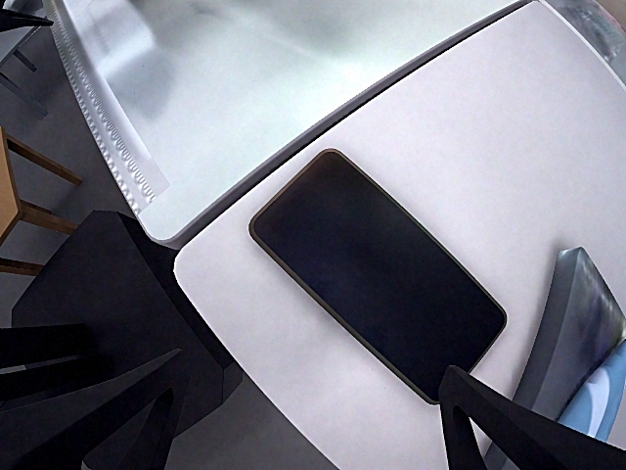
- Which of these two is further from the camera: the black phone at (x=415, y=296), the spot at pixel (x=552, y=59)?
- The spot at pixel (x=552, y=59), I'd say.
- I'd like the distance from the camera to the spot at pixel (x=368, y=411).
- Somewhere near 169 mm.
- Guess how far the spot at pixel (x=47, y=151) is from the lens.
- 1031 mm.
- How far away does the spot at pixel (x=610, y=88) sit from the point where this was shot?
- I'd estimate 217 mm.
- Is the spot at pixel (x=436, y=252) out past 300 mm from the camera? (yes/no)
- no
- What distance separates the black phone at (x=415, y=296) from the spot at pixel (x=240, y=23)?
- That's roughly 253 mm.
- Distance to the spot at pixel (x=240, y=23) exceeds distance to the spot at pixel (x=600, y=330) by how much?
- 75 mm, approximately.
